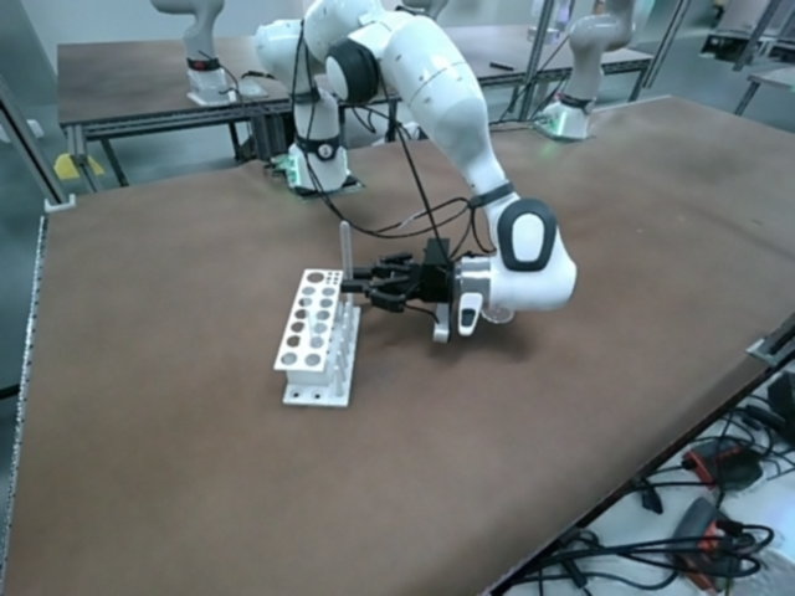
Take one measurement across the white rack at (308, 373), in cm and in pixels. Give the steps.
Actual size ≈ 23.8 cm
Opposite edges: (308, 405), (326, 270)
Size in the image = sqrt((326 - 308)^2 + (405 - 270)^2) = 136 px
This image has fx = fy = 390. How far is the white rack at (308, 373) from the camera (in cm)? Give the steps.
Depth = focal length * actual size / size in the image = 390 * 23.8 / 136 = 68.2 cm
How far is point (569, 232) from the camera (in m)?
1.039
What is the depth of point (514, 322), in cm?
78.6
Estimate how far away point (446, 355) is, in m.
0.713
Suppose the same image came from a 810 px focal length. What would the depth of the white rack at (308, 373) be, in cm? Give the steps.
Depth = focal length * actual size / size in the image = 810 * 23.8 / 136 = 141.8 cm
